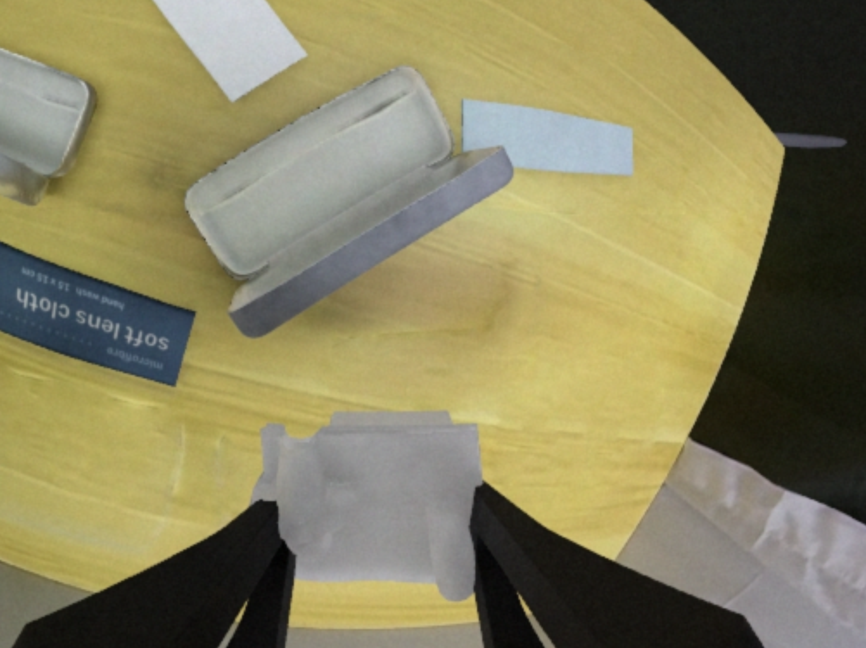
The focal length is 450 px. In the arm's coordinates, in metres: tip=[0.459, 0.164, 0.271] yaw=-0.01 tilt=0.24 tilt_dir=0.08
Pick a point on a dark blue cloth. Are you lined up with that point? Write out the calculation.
Dark blue cloth: at (120, 313)
Spot straight below the gripper: (308, 296)
Error right in the image: about -0.122 m
Error up in the image: about -0.003 m
Image right, in the arm's axes = (cos(yaw), sin(yaw)) = (cos(-0.01), sin(-0.01)) = (1.000, -0.010)
Image up, in the arm's axes = (-sin(yaw), cos(yaw)) = (0.010, 1.000)
Move = error right * image right + error up * image up = -0.122 * (1.000, -0.010) + (-0.003) * (0.010, 1.000) = (-0.122, -0.002) m
New position = tip + move = (0.459, 0.164) + (-0.122, -0.002) = (0.337, 0.162) m
Distance to move = sqrt((-0.122)^2 + (-0.002)^2) = 0.122 m
Lined up (within 0.02 m)? 0.122 >= 0.02, so no
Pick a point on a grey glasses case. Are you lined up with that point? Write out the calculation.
Grey glasses case: at (248, 213)
Spot straight below the gripper: (308, 296)
Error right in the image: about -0.035 m
Error up in the image: about 0.054 m
Image right, in the arm's axes = (cos(yaw), sin(yaw)) = (cos(-0.01), sin(-0.01)) = (1.000, -0.010)
Image up, in the arm's axes = (-sin(yaw), cos(yaw)) = (0.010, 1.000)
Move = error right * image right + error up * image up = -0.035 * (1.000, -0.010) + 0.054 * (0.010, 1.000) = (-0.034, 0.054) m
New position = tip + move = (0.459, 0.164) + (-0.034, 0.054) = (0.425, 0.218) m
Distance to move = sqrt((-0.034)^2 + 0.054^2) = 0.064 m
Lined up (within 0.02 m)? 0.064 >= 0.02, so no
